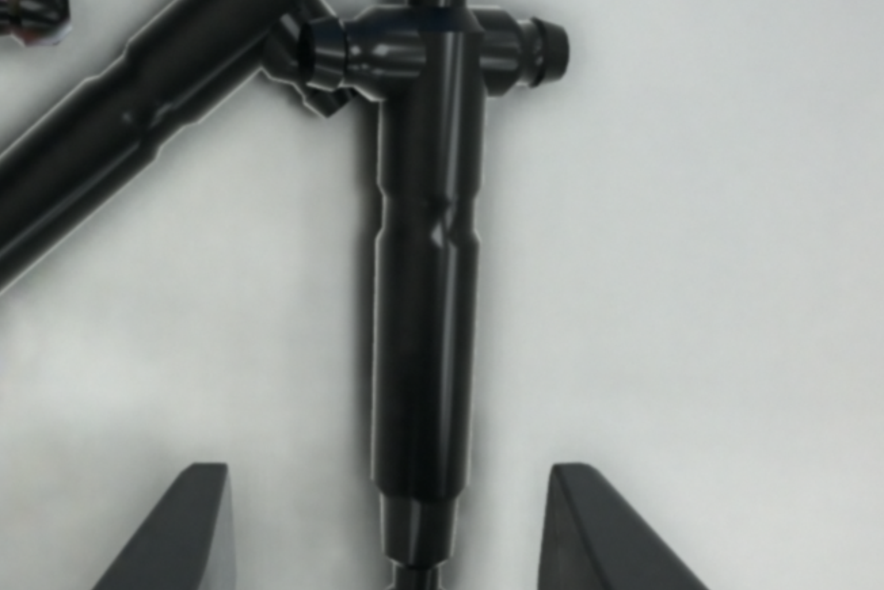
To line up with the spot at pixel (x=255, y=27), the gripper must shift left.
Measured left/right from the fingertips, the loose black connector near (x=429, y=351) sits 3 millimetres to the right.
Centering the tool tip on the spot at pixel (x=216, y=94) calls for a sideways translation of 13 millimetres to the left.
